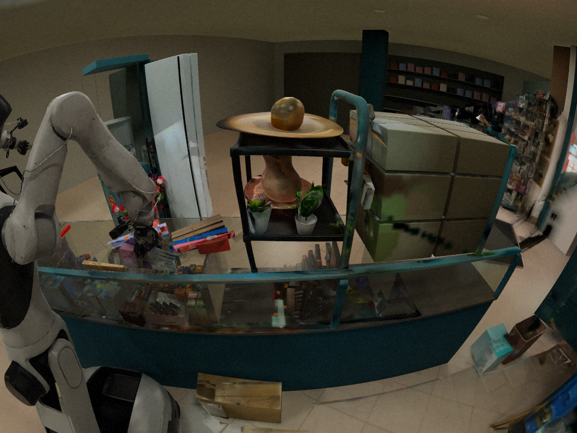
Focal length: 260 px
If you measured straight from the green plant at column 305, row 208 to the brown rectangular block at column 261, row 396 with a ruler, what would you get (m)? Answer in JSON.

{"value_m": 0.894}

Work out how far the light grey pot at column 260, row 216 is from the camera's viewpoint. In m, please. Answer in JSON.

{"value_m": 0.713}

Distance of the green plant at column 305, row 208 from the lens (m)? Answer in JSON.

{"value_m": 0.704}

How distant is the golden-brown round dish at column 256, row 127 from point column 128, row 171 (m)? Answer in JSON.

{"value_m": 0.356}

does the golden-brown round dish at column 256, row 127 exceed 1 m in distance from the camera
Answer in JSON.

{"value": false}

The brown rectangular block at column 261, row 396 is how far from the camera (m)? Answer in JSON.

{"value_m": 0.999}

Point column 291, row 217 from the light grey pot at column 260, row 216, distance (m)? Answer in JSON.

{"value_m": 0.161}

